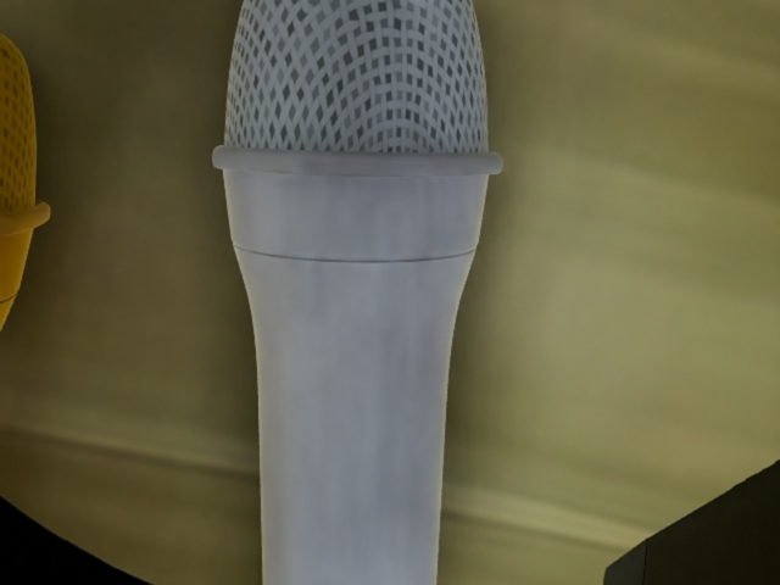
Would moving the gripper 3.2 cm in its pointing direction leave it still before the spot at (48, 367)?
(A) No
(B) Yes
B
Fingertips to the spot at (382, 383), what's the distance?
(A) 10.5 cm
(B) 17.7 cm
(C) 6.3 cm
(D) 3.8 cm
D
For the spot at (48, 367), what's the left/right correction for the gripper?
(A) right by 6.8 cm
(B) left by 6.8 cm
B
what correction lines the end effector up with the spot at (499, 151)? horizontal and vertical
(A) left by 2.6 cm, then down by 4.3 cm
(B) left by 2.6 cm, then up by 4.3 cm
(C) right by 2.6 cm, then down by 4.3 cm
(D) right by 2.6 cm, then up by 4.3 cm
D
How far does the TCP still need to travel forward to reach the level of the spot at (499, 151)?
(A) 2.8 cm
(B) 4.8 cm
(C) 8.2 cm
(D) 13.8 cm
C
